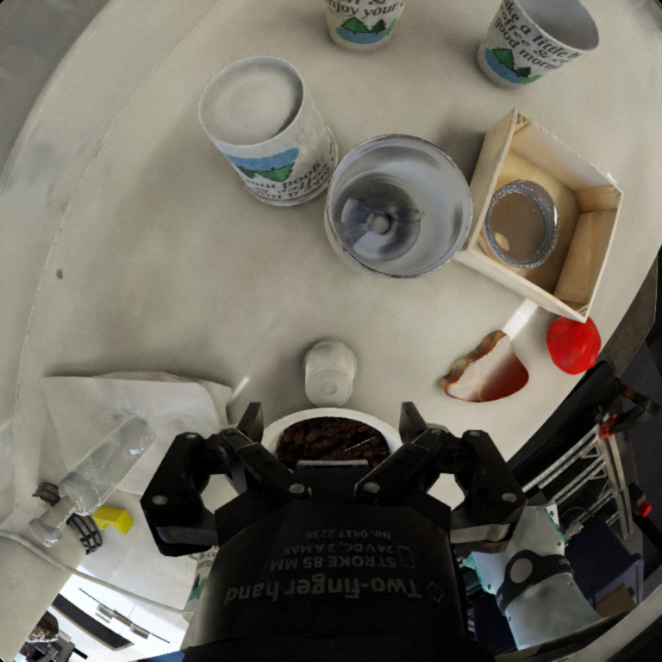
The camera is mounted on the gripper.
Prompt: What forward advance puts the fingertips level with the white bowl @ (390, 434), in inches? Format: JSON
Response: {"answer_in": 1.5}

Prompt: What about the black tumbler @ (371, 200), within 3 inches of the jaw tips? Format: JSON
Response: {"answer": false}

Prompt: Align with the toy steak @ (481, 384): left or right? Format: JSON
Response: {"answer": "right"}

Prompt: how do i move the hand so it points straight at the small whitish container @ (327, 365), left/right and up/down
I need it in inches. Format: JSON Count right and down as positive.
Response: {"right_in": -0.2, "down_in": -0.5}

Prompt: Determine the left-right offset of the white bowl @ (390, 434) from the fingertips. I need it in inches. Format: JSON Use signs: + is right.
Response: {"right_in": 1.9}

